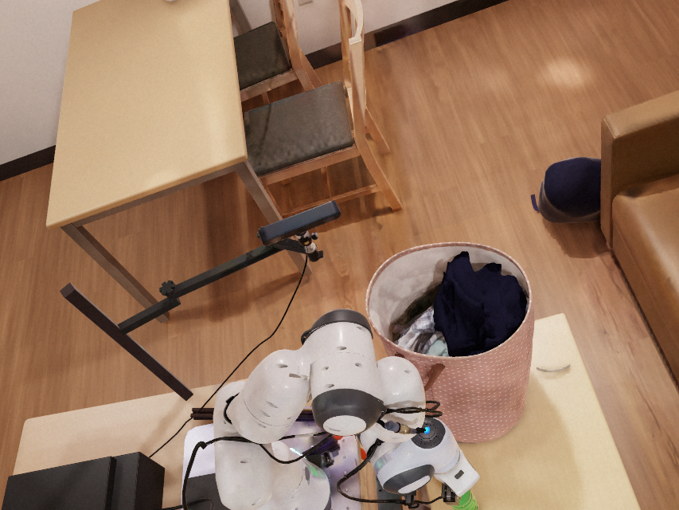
Distance between the spot at (495, 166) and the backpack at (559, 194) please
Use m. -> About 0.61 meters
which is deeper the backpack at (559, 194) or the dining chair at (295, 126) -> The dining chair
How far away does the spot at (341, 37) sit from the point where this was shot, in m? -> About 2.67 meters
How far is the spot at (495, 166) from where the picture was taken, in m? -> About 2.96 meters
For the log: distance between the dining chair at (295, 126) and the spot at (341, 37), in m? -> About 0.38 meters
Find the distance between the spot at (211, 101) and the camera. Use m. -> About 2.53 meters
distance from camera to the spot at (668, 343), in m? -> About 2.12 meters
